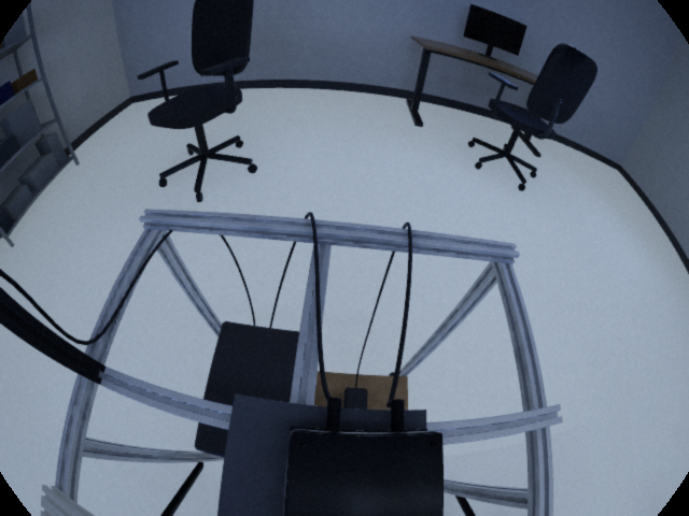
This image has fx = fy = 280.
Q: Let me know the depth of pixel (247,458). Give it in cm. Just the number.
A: 16
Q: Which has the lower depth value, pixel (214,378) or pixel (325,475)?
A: pixel (325,475)
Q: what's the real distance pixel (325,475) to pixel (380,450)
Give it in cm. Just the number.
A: 3
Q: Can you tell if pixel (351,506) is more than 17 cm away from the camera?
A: No.
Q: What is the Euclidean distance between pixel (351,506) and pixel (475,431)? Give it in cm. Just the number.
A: 14
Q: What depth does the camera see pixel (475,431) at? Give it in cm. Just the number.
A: 19
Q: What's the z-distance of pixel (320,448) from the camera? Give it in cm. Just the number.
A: 12
